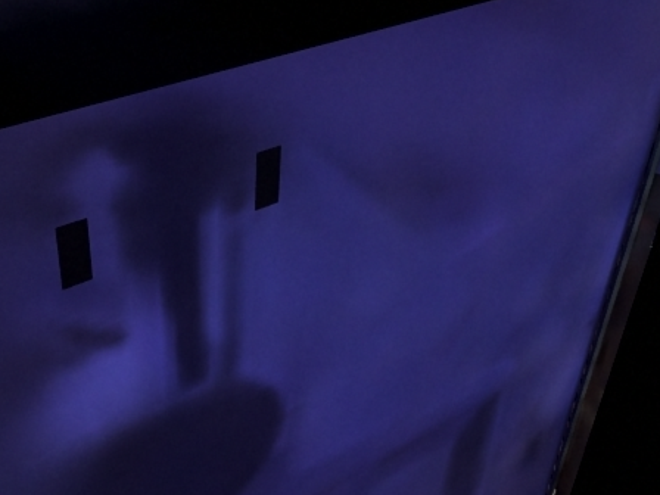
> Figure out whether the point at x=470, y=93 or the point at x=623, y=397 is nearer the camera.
The point at x=470, y=93 sits closer.
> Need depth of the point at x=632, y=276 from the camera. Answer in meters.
That's 2.09 m.
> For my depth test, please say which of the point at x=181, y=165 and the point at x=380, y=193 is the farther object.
It would be the point at x=380, y=193.
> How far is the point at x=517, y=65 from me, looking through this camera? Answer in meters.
The depth is 1.47 m.
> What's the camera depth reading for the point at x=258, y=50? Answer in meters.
I'd say 0.74 m.
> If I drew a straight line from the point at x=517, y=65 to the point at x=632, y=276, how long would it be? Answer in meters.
Approximately 0.80 m.
